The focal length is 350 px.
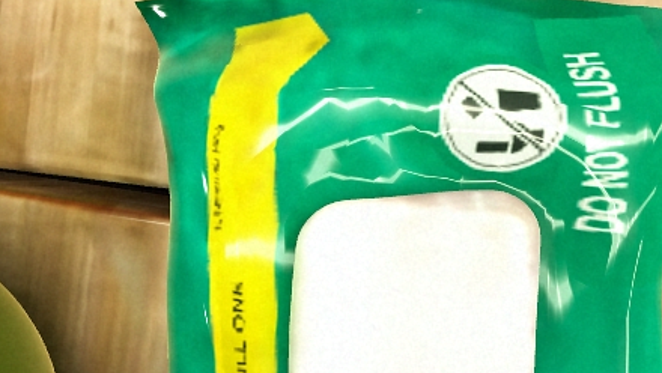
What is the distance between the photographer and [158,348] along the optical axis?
0.150 meters

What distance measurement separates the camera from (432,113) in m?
0.089

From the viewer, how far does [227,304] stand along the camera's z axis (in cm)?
9.4

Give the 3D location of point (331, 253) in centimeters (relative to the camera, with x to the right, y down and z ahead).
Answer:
(0.1, 1.6, 8.8)

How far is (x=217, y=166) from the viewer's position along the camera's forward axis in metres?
0.092

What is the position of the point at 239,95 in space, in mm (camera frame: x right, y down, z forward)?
(-23, -24, 93)

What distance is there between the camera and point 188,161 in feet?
0.308

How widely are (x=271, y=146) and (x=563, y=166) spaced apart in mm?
74

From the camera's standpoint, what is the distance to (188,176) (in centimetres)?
9.4

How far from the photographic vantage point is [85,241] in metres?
0.152

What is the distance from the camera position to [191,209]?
0.093 metres

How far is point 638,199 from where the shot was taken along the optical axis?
0.262 feet

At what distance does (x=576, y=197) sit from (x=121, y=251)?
0.526ft

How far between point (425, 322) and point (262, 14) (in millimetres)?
101

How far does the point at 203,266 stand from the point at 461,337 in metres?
0.067

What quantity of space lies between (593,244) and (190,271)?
102mm

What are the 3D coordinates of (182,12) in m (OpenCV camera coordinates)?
(-0.048, -0.058, 0.116)
